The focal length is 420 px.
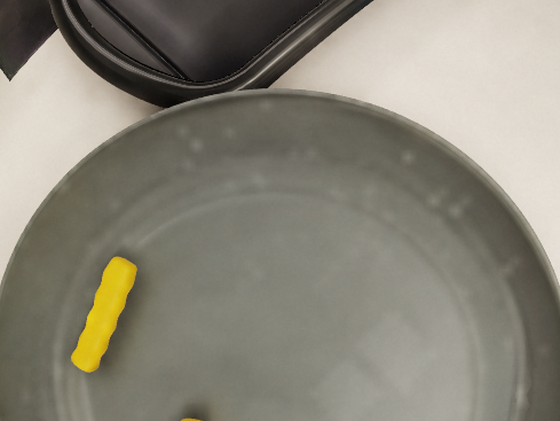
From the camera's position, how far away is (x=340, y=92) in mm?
189

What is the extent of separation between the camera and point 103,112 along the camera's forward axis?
0.639ft

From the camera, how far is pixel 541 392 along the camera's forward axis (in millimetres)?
142

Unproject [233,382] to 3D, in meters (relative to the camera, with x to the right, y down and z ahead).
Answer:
(-0.021, 0.073, 0.168)

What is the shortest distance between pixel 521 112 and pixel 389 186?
0.280 feet

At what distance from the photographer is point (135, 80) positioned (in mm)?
162

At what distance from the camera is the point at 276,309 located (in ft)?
0.562

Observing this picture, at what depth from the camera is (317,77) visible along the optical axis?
0.624 ft

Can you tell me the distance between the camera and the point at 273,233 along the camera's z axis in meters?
0.175

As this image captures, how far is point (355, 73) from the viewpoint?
7.46 inches

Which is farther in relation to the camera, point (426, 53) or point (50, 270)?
point (426, 53)

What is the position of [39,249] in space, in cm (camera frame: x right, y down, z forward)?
(-10.3, 1.4, 15.9)

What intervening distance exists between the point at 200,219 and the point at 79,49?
97mm

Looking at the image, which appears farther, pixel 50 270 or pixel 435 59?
pixel 435 59

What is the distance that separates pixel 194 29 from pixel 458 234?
0.157 metres

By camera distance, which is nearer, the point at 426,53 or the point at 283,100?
the point at 283,100

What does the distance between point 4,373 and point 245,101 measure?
0.511 feet

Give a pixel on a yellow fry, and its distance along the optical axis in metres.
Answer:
[108,303], 0.164 metres
